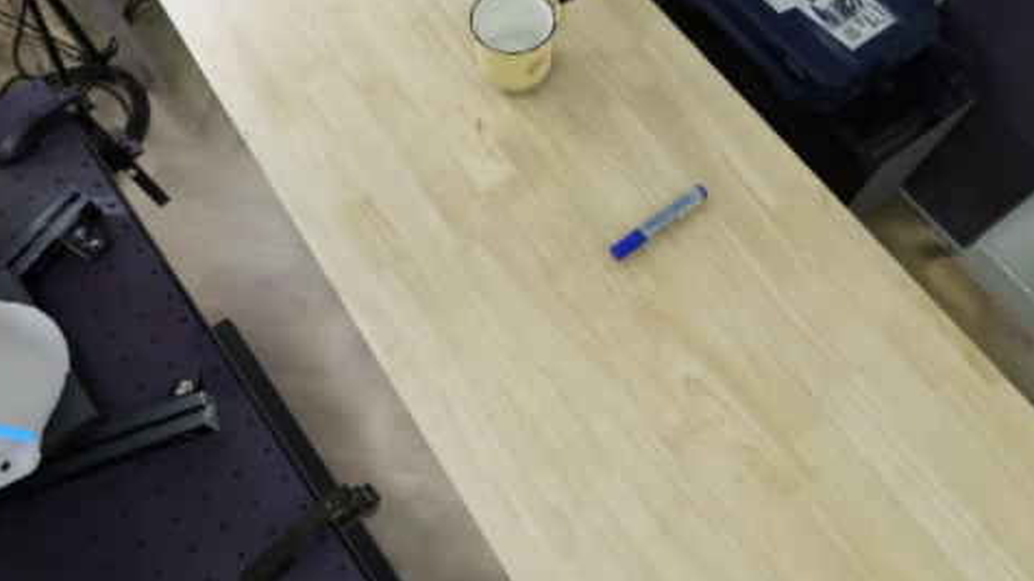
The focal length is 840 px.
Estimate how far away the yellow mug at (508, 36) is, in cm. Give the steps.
Physical size ≈ 8.8 cm
Edge pixels: (475, 36), (550, 36)
Size in the image = 550 - 475 = 75 px
Distance = focal length * physical size / size in the image = 840 * 8.8 / 75 = 98.6 cm
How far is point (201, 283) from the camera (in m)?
1.594
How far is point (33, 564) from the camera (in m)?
0.688
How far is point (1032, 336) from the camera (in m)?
1.577
